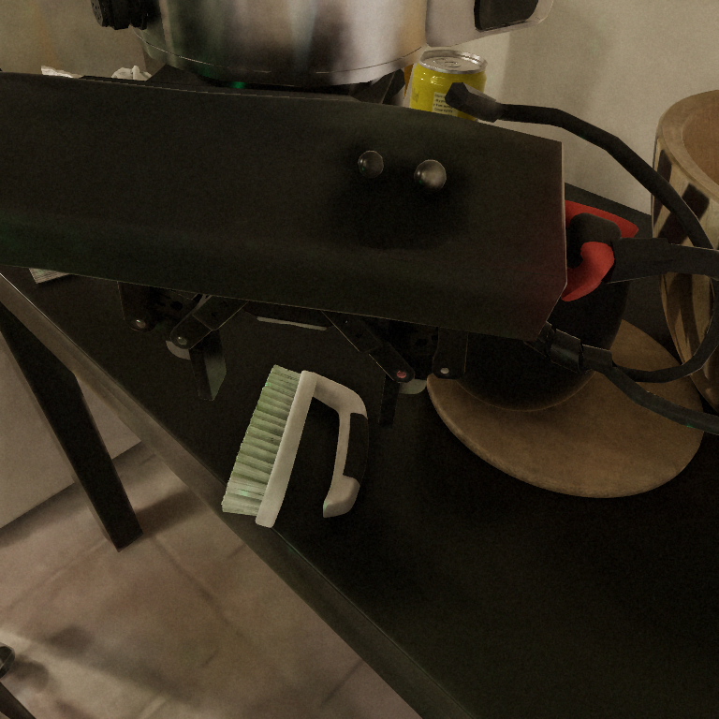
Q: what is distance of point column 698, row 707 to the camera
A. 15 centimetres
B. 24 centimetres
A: B
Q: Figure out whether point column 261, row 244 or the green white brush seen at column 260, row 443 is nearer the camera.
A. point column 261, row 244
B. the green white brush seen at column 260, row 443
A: A
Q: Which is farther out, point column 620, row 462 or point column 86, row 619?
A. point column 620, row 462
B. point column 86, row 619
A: B
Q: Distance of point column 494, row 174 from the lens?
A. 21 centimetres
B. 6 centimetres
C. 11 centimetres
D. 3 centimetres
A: C
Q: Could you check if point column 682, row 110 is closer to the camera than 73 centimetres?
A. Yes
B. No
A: A
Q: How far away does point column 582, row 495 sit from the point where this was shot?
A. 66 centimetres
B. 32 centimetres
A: B
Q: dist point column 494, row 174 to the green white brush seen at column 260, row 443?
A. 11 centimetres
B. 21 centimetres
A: B
